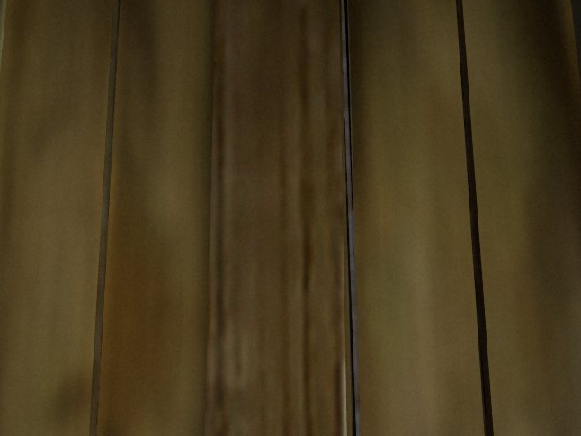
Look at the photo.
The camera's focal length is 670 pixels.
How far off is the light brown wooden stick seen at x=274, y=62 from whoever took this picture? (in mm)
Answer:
168mm
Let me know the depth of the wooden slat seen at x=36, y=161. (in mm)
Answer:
181mm
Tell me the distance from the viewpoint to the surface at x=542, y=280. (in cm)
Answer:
17.1cm
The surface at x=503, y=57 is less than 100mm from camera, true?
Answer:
no
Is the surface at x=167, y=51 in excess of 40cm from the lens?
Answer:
no
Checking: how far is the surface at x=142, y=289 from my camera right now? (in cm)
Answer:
17.3cm
